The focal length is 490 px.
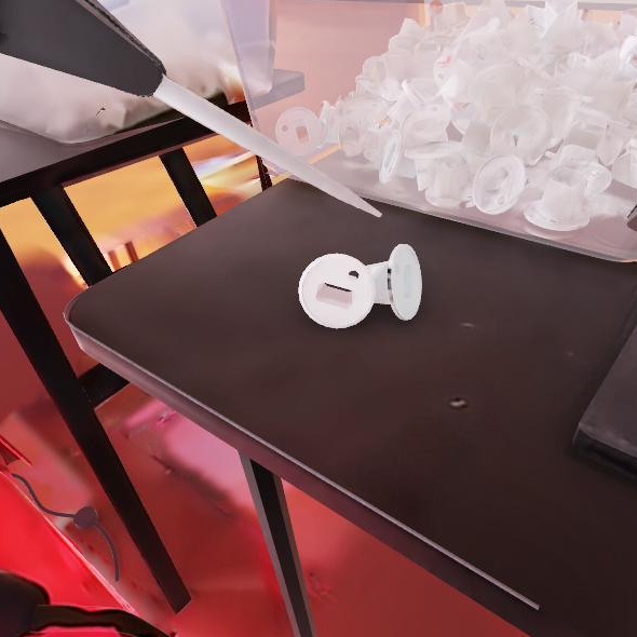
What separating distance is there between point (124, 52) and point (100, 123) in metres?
0.397

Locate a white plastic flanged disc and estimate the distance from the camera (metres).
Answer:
[350,313], 0.216 metres

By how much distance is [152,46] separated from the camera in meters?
0.497

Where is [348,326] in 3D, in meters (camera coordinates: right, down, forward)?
(0.014, 0.003, 0.217)

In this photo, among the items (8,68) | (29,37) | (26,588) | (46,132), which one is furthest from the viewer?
(8,68)

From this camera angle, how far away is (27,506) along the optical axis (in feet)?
1.564

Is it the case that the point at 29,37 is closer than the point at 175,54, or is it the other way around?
the point at 29,37

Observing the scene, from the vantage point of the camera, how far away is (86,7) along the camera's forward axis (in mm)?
95

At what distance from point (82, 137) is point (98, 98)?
3.8 centimetres

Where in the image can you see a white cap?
[401, 281]

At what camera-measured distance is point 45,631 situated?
37.1cm

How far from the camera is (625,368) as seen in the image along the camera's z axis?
174mm

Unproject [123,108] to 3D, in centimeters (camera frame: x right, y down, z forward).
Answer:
(-17.4, -18.9, 44.1)

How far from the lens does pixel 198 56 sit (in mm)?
488

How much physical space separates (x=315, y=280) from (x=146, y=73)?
0.122 metres

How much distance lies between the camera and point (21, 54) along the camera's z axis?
0.319ft

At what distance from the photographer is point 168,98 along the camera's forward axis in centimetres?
10.3

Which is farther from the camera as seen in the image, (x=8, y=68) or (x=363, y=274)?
(x=8, y=68)
